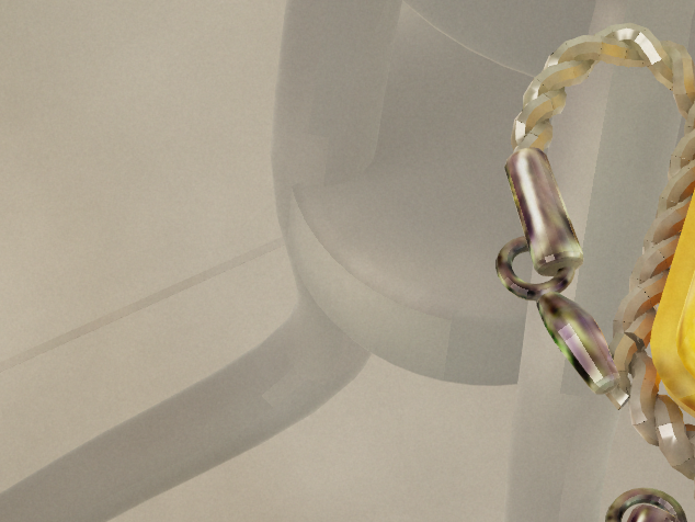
1. So how far away from us is the twisted rope bracelet located at (555, 248) in this picture? Give it in millimeters.
249 millimetres
2. How far off is the spot at (535, 167) from whoever took this picture? Give it in millimeters.
254 millimetres
3. Depth estimate for the spot at (639, 32), please. Give it in millimeters.
266 millimetres
4. Guess how far the spot at (536, 112) is from the lens. Give it in millimeters.
260 millimetres
5. What is the depth value of the spot at (580, 61)? Give it in millimeters.
265 millimetres
